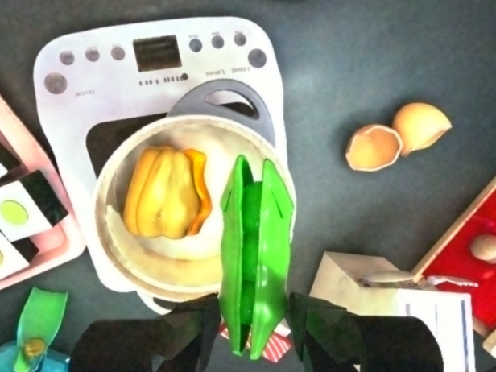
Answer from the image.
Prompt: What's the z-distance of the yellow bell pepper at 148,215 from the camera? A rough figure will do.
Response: 0.18 meters.

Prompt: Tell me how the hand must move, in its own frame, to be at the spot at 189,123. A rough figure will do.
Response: 0.03 meters left, then 0.09 meters up, then 0.02 meters forward.

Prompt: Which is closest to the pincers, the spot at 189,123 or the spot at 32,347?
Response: The spot at 189,123.

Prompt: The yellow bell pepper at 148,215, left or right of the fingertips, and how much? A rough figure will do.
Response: 0.06 meters left.

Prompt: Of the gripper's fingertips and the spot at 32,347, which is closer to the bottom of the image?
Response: The spot at 32,347.

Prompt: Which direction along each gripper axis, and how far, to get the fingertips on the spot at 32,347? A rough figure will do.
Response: 0.17 meters left, then 0.07 meters down, then 0.09 meters forward.

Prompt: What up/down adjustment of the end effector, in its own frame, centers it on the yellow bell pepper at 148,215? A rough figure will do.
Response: 0.04 meters up.

